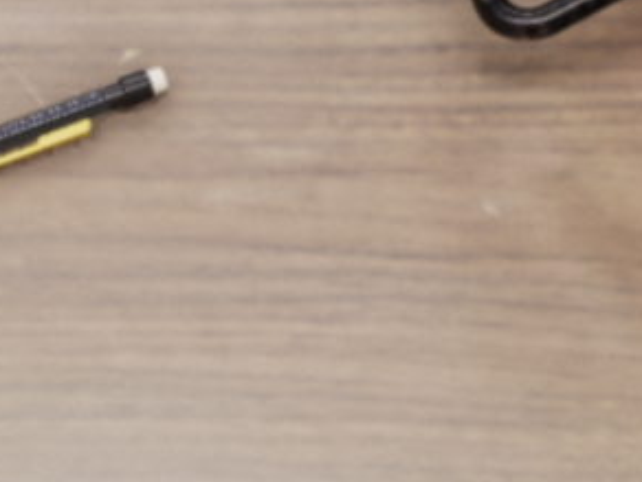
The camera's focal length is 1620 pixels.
Distance of the point at (629, 62) from the lens?
=> roughly 41.9 cm
Estimate the true distance between the point at (18, 188) and the point at (629, 62).
=> roughly 15.8 cm
Could you estimate how far the point at (618, 100) is from the camera?
=> roughly 41.5 cm
